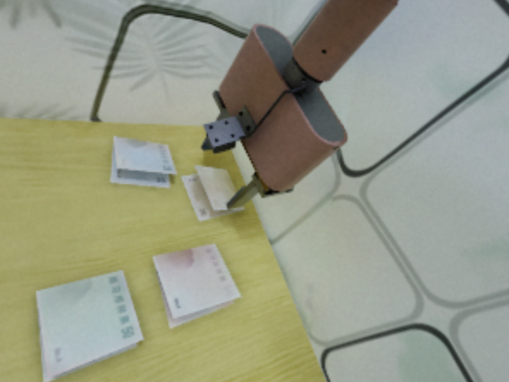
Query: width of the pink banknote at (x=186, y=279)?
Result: 7.4 cm.
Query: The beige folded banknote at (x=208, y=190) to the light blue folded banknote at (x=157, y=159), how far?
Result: 7.5 cm.
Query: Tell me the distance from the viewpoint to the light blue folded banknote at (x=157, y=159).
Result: 39.8 cm.
